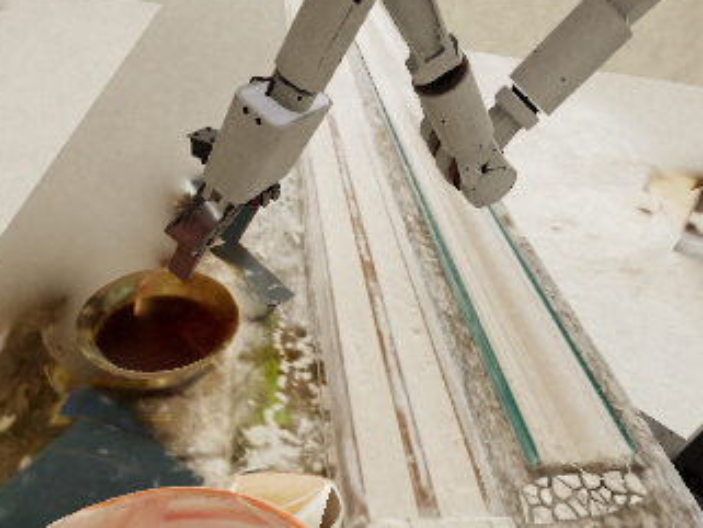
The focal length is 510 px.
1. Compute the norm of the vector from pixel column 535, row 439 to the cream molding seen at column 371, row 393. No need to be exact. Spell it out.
nineteen centimetres
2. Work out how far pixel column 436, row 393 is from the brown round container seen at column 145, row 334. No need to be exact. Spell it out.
thirty-five centimetres
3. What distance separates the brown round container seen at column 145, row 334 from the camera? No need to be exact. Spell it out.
sixty-one centimetres
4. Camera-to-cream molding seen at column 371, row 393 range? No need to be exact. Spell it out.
fifty-eight centimetres
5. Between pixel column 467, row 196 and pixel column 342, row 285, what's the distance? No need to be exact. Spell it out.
twenty-two centimetres
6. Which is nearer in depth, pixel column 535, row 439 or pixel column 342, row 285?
pixel column 535, row 439
